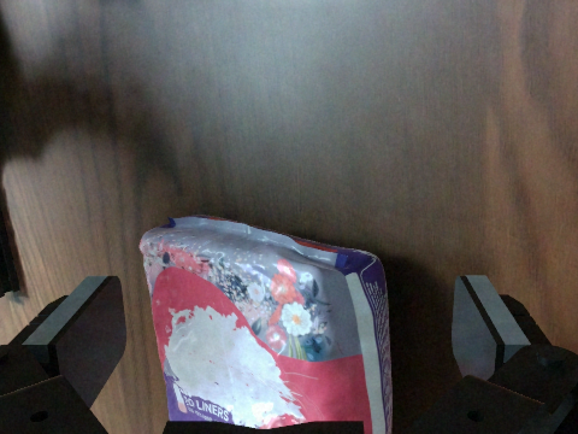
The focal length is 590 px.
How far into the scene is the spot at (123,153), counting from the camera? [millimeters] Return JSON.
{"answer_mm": 372}
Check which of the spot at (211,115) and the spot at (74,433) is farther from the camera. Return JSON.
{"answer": "spot at (211,115)"}
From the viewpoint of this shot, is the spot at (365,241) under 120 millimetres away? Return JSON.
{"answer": false}
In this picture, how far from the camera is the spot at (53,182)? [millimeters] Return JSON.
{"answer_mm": 427}
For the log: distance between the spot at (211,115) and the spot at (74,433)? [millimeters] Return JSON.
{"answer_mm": 252}
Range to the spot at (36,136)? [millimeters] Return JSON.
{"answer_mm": 423}
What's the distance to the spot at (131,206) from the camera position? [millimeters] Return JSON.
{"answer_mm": 382}
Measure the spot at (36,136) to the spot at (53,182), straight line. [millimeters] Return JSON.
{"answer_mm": 33}
